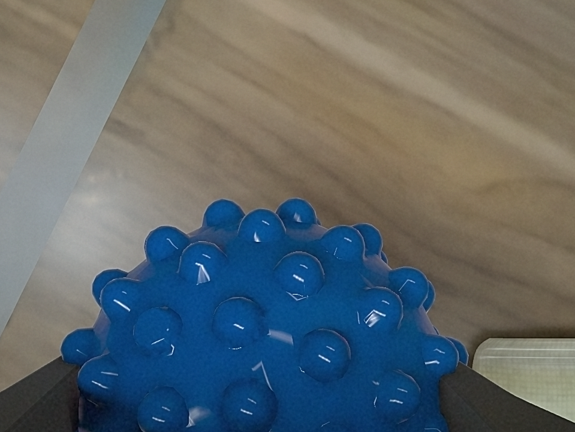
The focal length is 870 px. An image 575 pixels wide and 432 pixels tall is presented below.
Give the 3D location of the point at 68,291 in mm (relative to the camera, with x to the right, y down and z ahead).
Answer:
(-62, 21, 246)

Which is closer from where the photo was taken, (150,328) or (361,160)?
(150,328)

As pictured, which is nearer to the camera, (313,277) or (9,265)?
(313,277)

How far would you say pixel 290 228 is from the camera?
0.438 feet

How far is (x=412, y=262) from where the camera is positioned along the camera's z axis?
24.6cm

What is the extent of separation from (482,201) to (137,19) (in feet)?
0.360

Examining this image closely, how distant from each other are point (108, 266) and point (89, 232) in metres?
0.011

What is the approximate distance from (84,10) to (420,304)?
15.3 cm

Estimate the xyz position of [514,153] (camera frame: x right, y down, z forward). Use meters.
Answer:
(0.063, -0.017, 0.245)

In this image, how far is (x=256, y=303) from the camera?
118 mm

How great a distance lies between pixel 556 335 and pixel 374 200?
0.207 ft

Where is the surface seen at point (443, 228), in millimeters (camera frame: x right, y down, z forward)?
(44, 3, 246)

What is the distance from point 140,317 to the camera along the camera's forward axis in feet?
0.392

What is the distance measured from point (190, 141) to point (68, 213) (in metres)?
0.040

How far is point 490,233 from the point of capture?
24.6cm

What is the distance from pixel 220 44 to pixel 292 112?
28 mm

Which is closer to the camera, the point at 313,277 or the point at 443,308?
the point at 313,277

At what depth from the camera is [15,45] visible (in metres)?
0.244

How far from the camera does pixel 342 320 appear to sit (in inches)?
4.70

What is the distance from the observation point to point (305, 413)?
0.372 feet

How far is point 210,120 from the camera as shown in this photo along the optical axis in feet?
0.802
